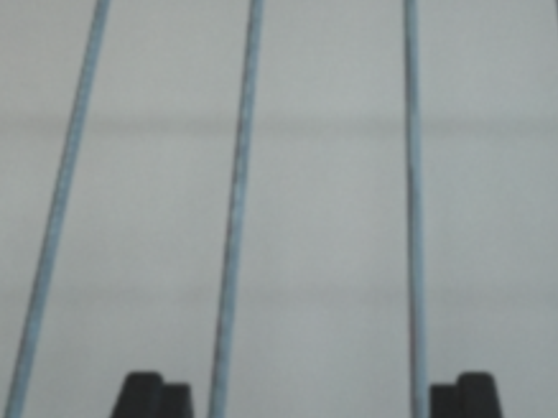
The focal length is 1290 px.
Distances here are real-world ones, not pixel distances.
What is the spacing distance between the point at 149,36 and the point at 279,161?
1.77 inches

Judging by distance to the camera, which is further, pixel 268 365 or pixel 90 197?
pixel 90 197

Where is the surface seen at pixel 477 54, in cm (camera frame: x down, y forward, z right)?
(-3.2, 26.4, 4.1)

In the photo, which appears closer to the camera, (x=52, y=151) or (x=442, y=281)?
(x=442, y=281)

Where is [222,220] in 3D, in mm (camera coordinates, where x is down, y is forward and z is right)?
(2, 239, -10)

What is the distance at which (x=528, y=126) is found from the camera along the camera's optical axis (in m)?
0.251

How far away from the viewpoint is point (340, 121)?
0.833ft

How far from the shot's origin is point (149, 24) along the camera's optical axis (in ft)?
0.902

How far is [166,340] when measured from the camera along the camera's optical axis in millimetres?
223

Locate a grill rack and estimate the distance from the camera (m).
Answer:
[225, 345], 0.167 m

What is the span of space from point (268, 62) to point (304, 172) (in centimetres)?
3.1

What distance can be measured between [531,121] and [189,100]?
0.068 metres

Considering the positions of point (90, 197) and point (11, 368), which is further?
point (90, 197)

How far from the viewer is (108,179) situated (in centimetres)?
24.7

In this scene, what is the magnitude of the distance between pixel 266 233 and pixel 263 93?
0.036 metres

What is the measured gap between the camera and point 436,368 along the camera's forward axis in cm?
21.6

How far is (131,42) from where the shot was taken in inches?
10.69

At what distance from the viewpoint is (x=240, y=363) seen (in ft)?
0.718
